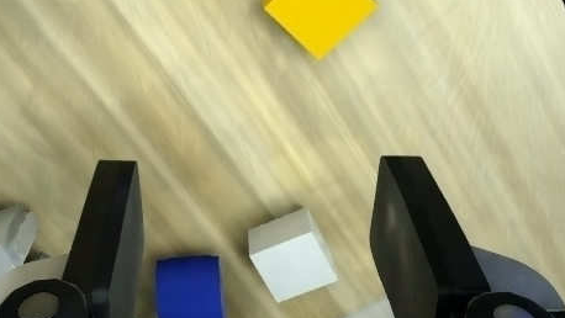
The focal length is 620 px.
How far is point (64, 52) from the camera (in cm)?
27.6
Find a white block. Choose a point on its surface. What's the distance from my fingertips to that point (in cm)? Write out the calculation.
Where the fingertips would meet: at (256, 193), depth ≈ 12.8 cm
White block: at (290, 259), depth ≈ 28.9 cm
Ahead = object depth - fingertip depth = 28.9 - 12.8 = 16.1 cm
Right of the fingertips ≈ 2.5 cm
Down from the fingertips ≈ 6.2 cm
Straight-line distance = sqrt(ahead^2 + right^2 + down^2) = sqrt(16.1^2 + 2.5^2 + 6.2^2) = 17.4 cm
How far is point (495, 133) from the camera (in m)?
0.289
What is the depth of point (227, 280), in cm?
32.6
